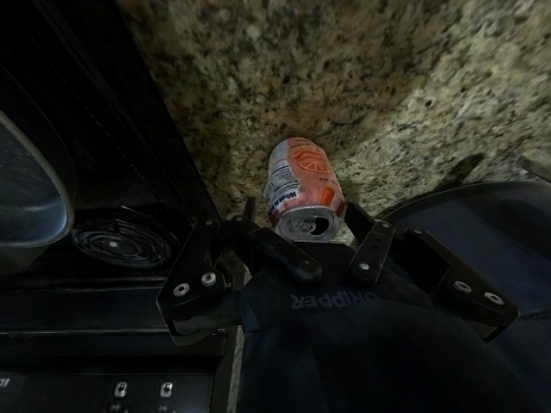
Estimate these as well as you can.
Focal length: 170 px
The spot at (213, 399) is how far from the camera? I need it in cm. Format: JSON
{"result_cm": 24.8}
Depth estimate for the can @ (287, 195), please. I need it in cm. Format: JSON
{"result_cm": 12.9}
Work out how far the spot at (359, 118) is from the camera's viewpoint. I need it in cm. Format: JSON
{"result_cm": 19.0}
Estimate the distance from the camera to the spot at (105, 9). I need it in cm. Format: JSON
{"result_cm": 12.7}
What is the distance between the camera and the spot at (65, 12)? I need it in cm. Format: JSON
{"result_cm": 10.3}
